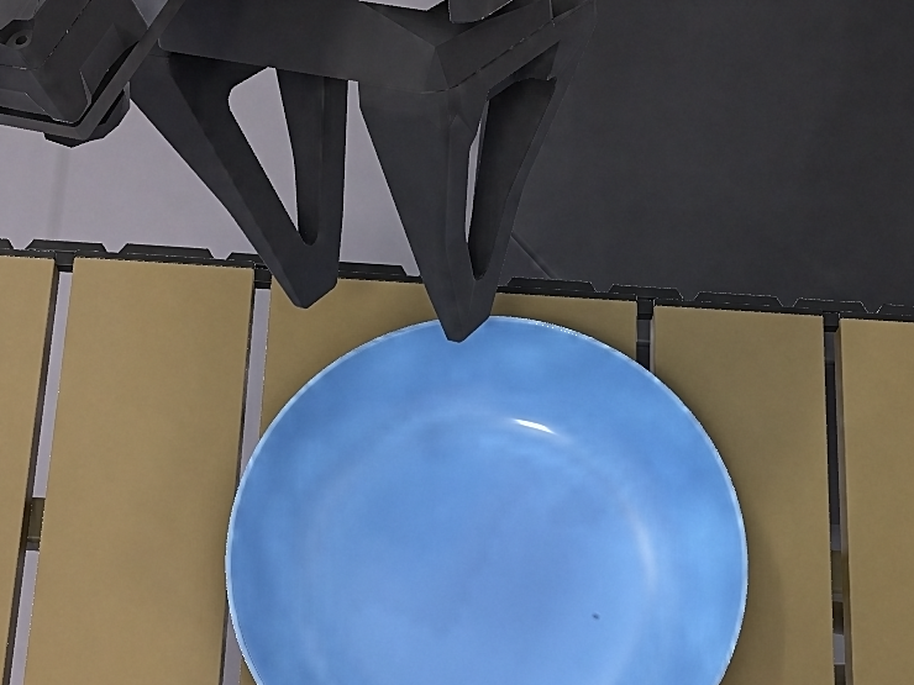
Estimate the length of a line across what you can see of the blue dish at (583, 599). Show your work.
Real span ~ 13.4 cm
Edge pixels: (226, 567), (748, 567)
Span in pixels = 748 - 226 = 522 px
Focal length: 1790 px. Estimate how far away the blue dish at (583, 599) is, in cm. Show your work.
Distance = focal length * real span / span in pixels = 1790 * 13.4 / 522 = 46.0 cm
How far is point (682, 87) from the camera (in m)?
0.781
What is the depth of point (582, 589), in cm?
48.7
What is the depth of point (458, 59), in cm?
34.7
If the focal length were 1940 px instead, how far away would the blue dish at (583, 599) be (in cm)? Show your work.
Distance = focal length * real span / span in pixels = 1940 * 13.4 / 522 = 49.8 cm
